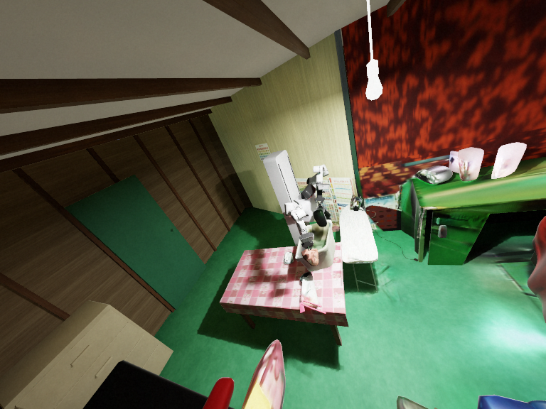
Say whether point column 254, row 11 sits closer to the lens than point column 530, row 375 does. yes
I want to know how far point column 354, row 289 is from the camera. approximately 2.07m
What's the spatial distance between point column 407, row 326 and point column 254, row 11? approximately 2.43m
For this image, determine the depth of point column 334, row 360. approximately 1.61m
